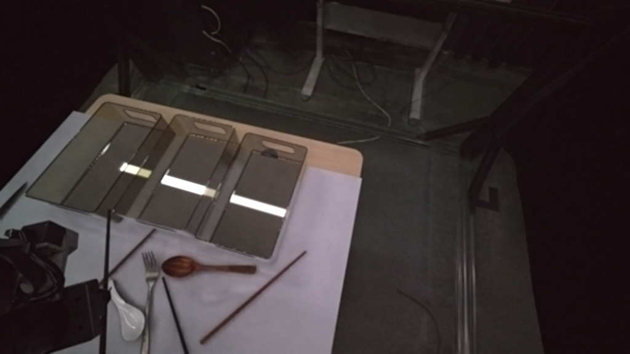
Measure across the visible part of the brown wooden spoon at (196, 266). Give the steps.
Actual size ~ 18.8 cm
Edge pixels: (161, 266), (256, 266)
Size in the image = 256 - 161 = 95 px
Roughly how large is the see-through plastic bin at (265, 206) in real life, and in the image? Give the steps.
Actual size ~ 26.9 cm
Edge pixels: (233, 253), (271, 137)
Size in the image = sqrt((271 - 233)**2 + (253 - 137)**2) = 122 px
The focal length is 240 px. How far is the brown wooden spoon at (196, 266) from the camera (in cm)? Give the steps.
Distance = focal length * actual size / size in the image = 240 * 18.8 / 95 = 47.5 cm
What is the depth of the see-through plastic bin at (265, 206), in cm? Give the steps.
Distance = focal length * actual size / size in the image = 240 * 26.9 / 122 = 52.9 cm
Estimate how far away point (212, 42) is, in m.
1.383
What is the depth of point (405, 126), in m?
1.475
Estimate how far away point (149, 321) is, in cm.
44.2
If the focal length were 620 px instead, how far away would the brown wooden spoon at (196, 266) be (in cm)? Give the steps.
Distance = focal length * actual size / size in the image = 620 * 18.8 / 95 = 122.7 cm
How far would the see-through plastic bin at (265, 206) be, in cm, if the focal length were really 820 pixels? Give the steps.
Distance = focal length * actual size / size in the image = 820 * 26.9 / 122 = 180.8 cm
